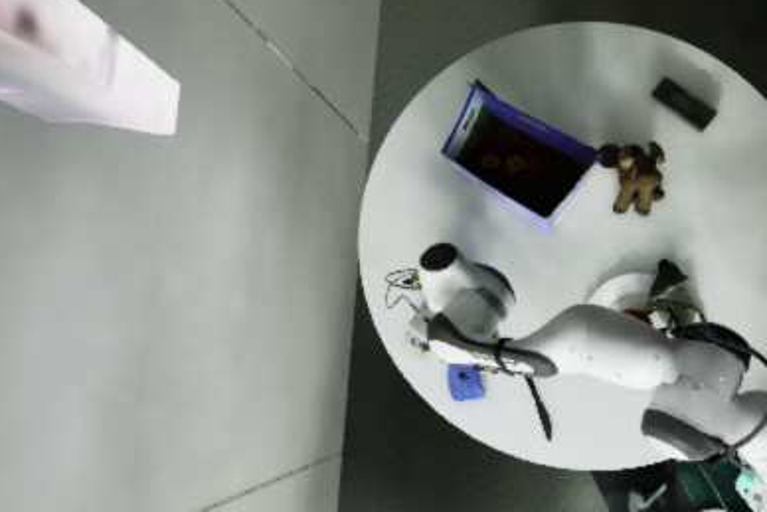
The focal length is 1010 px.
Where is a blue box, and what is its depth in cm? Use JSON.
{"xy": [516, 153], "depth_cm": 211.2}
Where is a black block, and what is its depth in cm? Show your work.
Location: (684, 105)
Endpoints: (656, 86), (709, 122)
Size in pixels = √((709 − 656)² + (122 − 86)²) = 64 px
True size ≈ 12.4 cm
Distance = focal length × true size ÷ size in pixels = 1010 × 12.4 ÷ 64 = 195.7 cm
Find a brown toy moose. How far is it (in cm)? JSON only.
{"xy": [641, 167], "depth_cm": 188.3}
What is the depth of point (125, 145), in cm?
156.5
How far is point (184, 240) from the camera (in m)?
1.819
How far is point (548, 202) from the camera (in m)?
2.080
